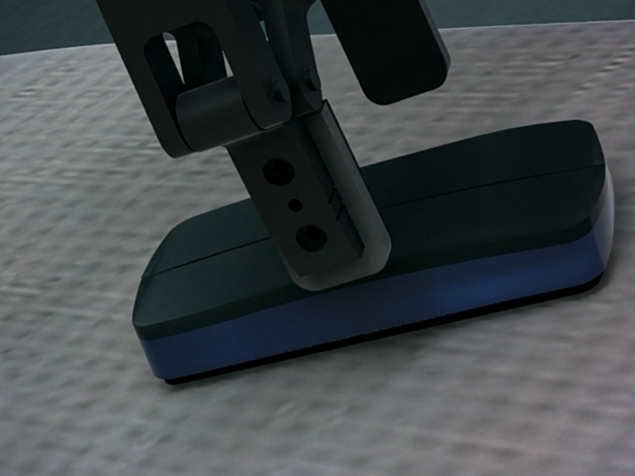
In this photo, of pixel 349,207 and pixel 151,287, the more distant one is pixel 151,287.
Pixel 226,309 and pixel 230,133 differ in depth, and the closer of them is pixel 230,133.
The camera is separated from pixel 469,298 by 47.0cm.
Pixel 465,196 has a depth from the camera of 48.5cm.
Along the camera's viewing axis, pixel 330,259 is 44.0cm out.
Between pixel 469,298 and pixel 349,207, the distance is 4.5cm.
